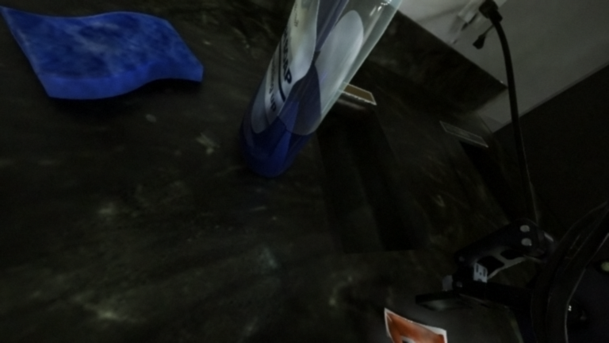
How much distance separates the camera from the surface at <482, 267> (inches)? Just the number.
6.7
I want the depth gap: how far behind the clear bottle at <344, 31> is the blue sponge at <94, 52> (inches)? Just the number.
2.9
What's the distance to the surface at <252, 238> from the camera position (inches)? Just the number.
6.6
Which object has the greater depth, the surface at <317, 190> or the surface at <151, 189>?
surface at <317, 190>
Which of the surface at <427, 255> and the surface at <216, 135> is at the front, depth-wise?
surface at <216, 135>
